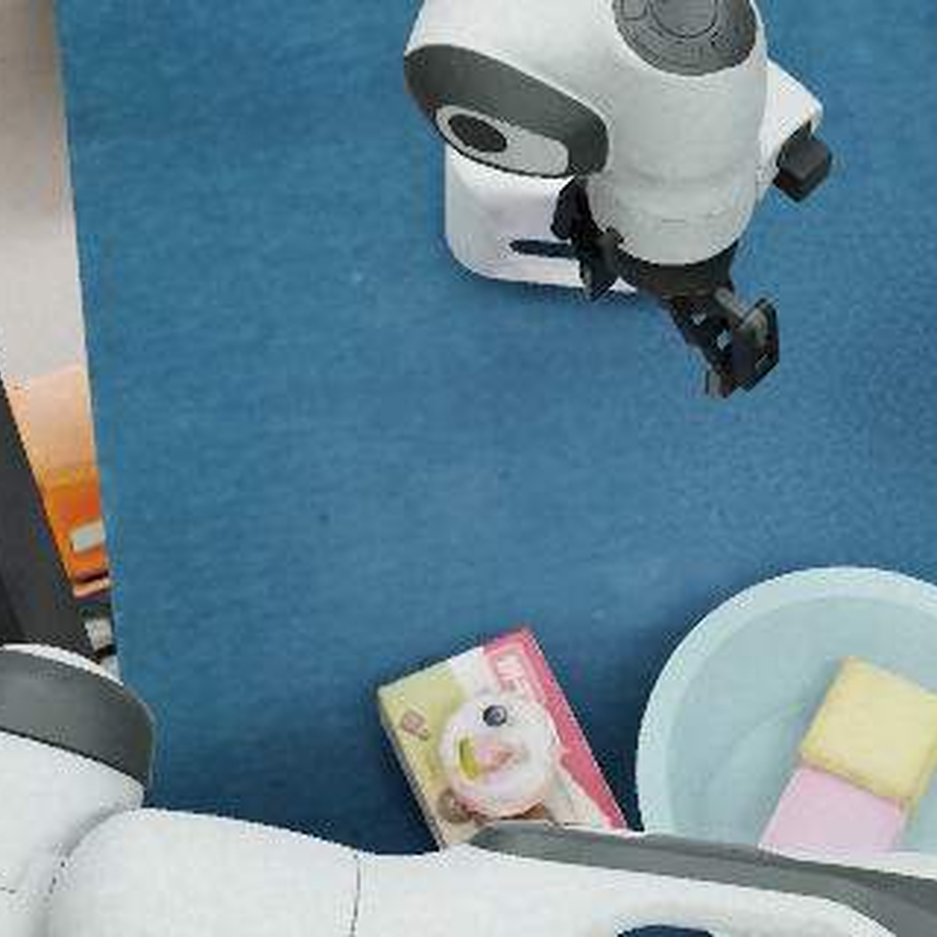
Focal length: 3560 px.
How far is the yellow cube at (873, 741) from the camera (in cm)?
221.2
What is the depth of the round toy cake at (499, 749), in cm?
207.9
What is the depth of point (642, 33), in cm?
169.2
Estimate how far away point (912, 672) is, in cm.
214.8
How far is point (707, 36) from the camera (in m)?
1.699
